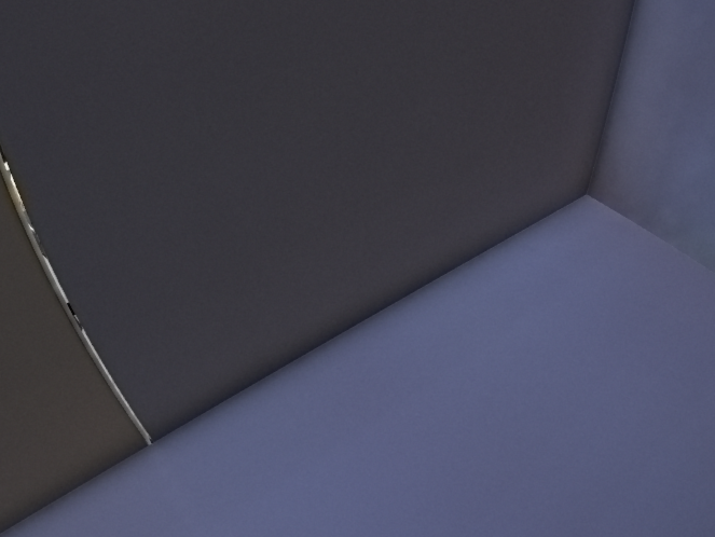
point (x=47, y=170) observed depth - 5.9 inches
point (x=551, y=416) to point (x=303, y=53) depth separation - 2.2 inches
real distance point (x=47, y=170) to point (x=303, y=53) - 4.0 inches
point (x=227, y=81) distance from lens - 6.9 inches
d(point (x=227, y=81), point (x=311, y=228)) - 3.3 inches
point (x=325, y=373) depth from viewpoint - 10.7 inches
depth to point (x=311, y=228) - 9.4 inches
